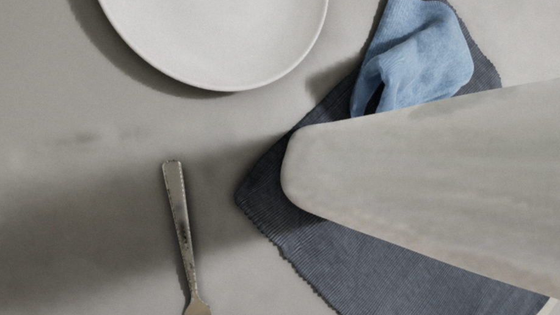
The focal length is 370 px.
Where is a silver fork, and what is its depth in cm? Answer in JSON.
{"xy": [199, 309], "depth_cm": 33.4}
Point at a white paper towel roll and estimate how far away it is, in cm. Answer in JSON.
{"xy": [439, 201], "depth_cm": 15.3}
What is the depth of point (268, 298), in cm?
36.2
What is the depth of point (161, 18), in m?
0.298
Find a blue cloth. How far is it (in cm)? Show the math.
Location: (425, 70)
Opposite edges: (367, 48), (464, 85)
Size in pixels = √((464 − 367)² + (85 − 48)²) = 104 px
Actual size ≈ 10.9 cm
Distance = focal length × actual size / size in pixels = 370 × 10.9 / 104 = 38.8 cm
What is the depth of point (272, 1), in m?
0.331
